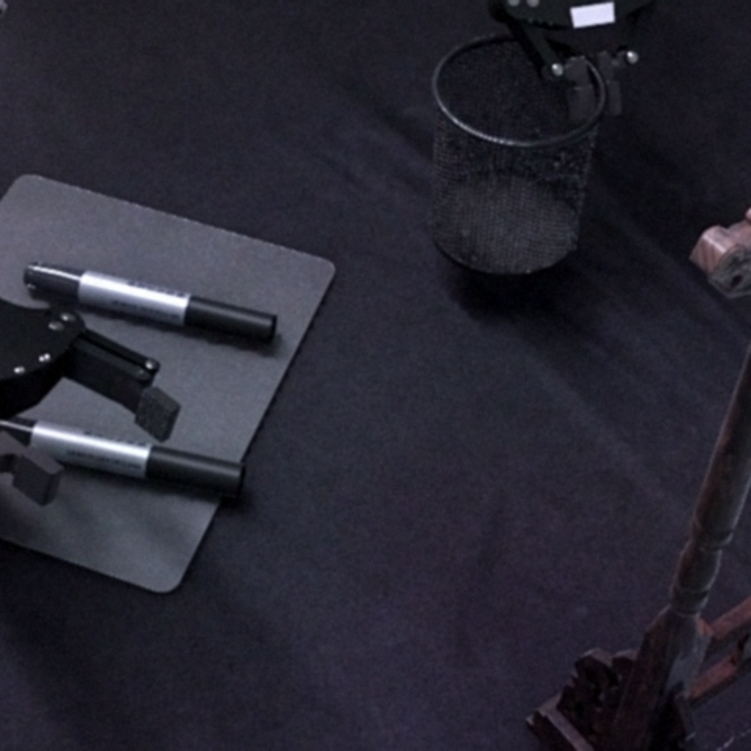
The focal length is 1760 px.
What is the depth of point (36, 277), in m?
0.935
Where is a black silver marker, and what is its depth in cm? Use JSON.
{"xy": [185, 313], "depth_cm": 92.2}
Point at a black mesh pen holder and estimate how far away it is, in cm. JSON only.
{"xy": [504, 240], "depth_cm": 90.5}
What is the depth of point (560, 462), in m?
0.892
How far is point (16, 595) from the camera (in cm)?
82.5
